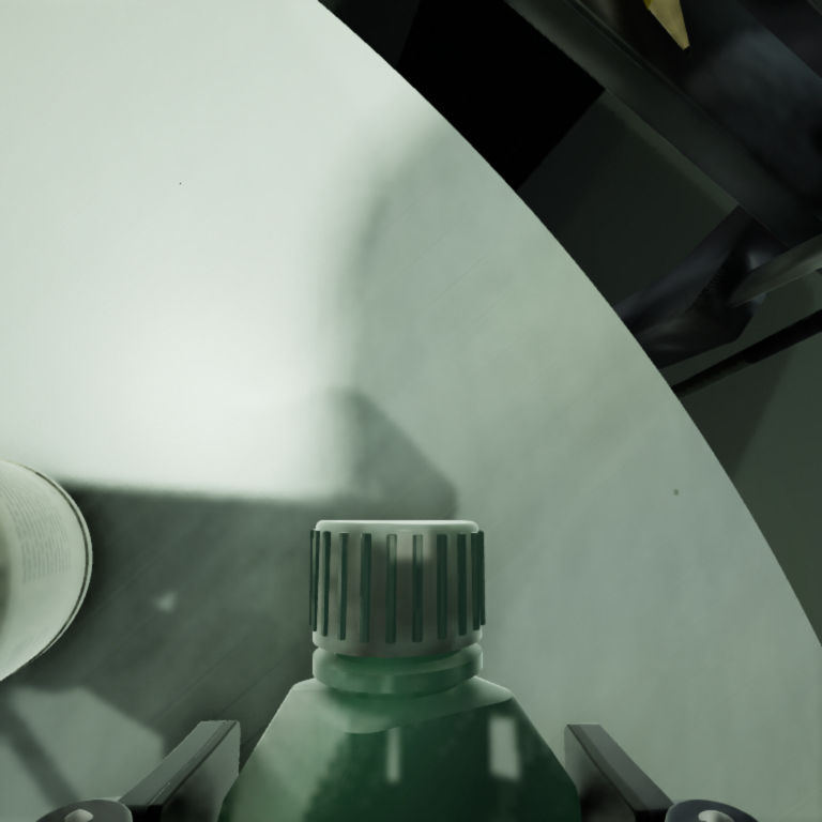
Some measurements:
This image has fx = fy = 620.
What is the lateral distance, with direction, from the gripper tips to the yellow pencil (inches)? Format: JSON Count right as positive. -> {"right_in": 3}
